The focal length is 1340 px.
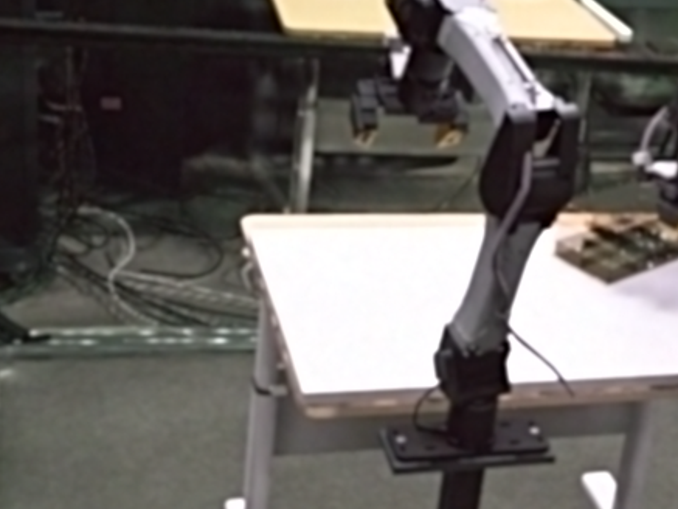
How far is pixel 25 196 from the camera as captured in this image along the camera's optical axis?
3205 mm

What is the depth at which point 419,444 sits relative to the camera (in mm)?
1665

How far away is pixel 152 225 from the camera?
3.702 m

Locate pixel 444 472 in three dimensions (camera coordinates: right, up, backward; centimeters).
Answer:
(13.5, -27.7, -172.1)

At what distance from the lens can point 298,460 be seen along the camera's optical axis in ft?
9.086

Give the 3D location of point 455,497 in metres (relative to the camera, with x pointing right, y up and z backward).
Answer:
(0.147, -0.305, -1.701)

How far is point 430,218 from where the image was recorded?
2.385 meters

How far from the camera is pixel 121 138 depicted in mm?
3681

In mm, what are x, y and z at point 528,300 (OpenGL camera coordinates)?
(295, -72, -2085)

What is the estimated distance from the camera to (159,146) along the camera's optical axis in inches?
141.59

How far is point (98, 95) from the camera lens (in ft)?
12.126

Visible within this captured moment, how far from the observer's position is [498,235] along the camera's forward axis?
1475 mm

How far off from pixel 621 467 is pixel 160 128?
63.13 inches
